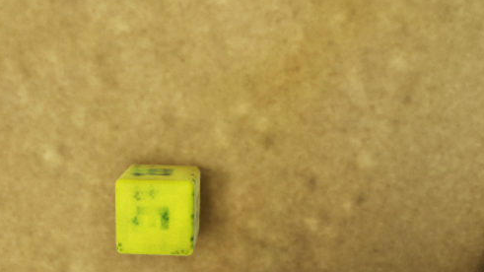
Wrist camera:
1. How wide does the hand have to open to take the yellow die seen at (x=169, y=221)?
about 4 cm
